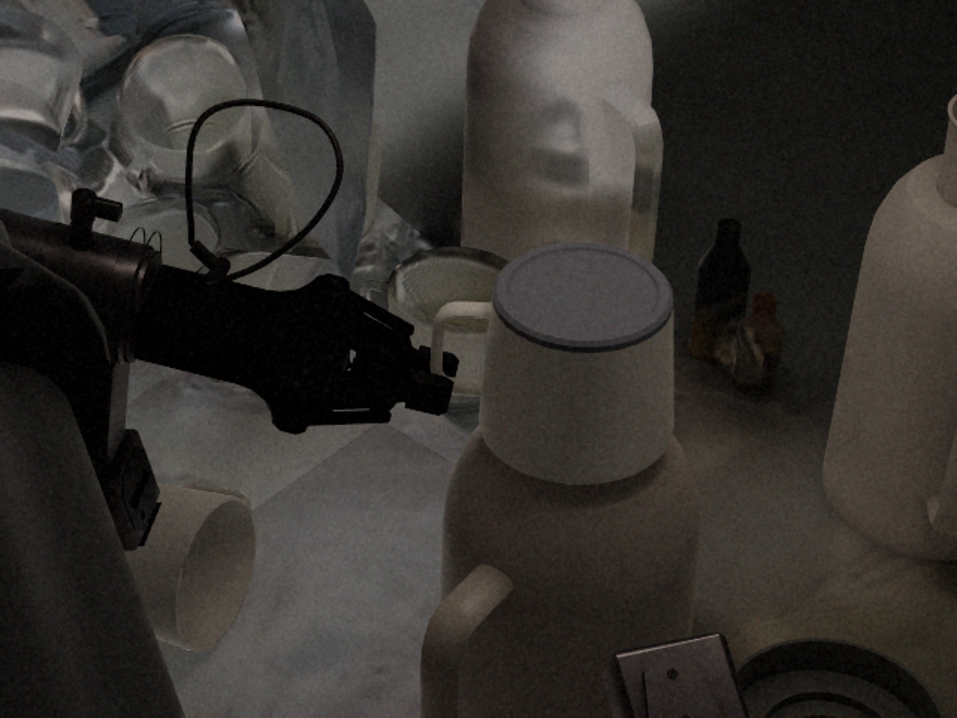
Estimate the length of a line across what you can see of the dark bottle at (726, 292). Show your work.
Physical span ≈ 3.5 cm
Edges: (695, 289), (747, 294)
Apparent span = √((747 − 695)² + (294 − 289)²) = 52 px
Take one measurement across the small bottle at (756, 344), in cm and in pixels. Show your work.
Physical span ≈ 3.2 cm
Edges: (735, 341), (783, 348)
Apparent span = √((783 − 735)² + (348 − 341)²) = 49 px
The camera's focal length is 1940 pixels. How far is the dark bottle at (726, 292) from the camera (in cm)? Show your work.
Distance = focal length × physical span ÷ apparent span = 1940 × 3.5 ÷ 52 = 130.6 cm
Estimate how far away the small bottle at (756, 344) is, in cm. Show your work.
Distance = focal length × physical span ÷ apparent span = 1940 × 3.2 ÷ 49 = 126.7 cm
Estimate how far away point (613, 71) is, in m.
1.258
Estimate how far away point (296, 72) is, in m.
1.282
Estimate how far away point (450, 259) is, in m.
1.322
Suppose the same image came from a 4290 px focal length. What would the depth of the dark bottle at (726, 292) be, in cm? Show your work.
Distance = focal length × physical span ÷ apparent span = 4290 × 3.5 ÷ 52 = 288.8 cm
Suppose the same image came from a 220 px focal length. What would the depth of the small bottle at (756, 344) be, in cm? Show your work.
Distance = focal length × physical span ÷ apparent span = 220 × 3.2 ÷ 49 = 14.4 cm
